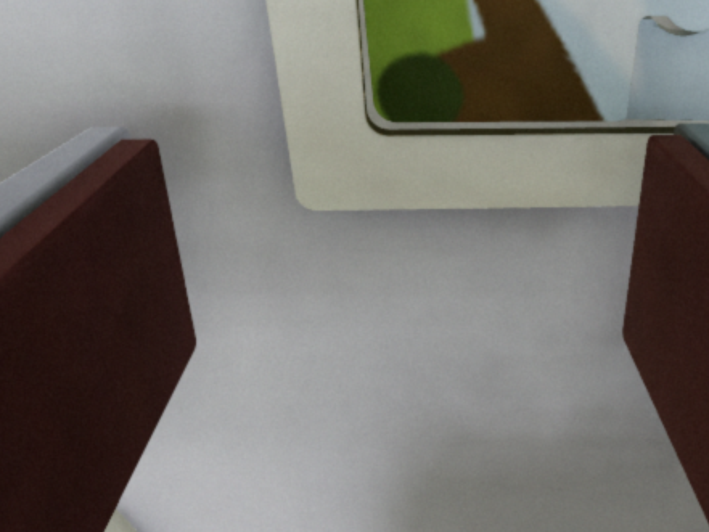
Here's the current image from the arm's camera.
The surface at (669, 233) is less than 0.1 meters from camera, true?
yes
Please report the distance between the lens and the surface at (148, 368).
Its depth is about 0.069 meters.
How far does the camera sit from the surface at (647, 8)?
Roughly 0.072 meters.
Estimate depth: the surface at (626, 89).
I'd say 0.077 meters.
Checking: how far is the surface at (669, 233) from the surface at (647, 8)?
It's about 0.025 meters.
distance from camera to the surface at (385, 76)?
About 0.081 meters from the camera.
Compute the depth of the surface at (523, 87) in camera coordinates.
It's 0.079 meters away.
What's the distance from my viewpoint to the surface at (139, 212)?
It's roughly 0.068 meters from the lens.
